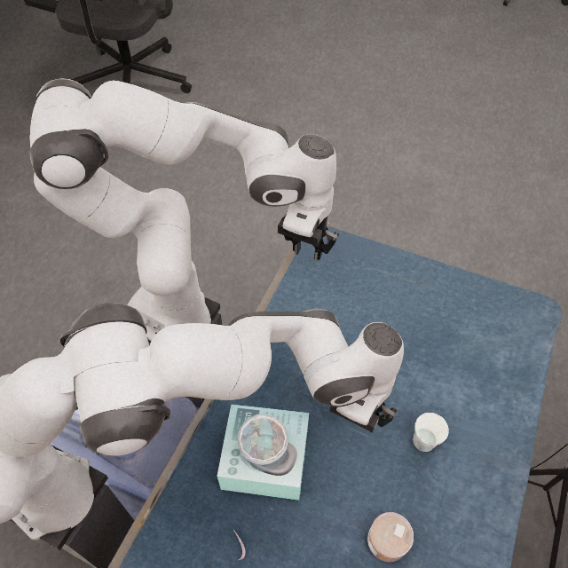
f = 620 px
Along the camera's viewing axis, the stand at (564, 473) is six feet out.
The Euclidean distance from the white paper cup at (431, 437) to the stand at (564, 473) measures two feet.
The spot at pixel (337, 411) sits four feet from the camera.
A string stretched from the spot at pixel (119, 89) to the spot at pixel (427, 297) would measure three feet.
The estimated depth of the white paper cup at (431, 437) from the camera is five feet.
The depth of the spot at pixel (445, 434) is four feet.
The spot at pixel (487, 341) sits five feet from the camera.
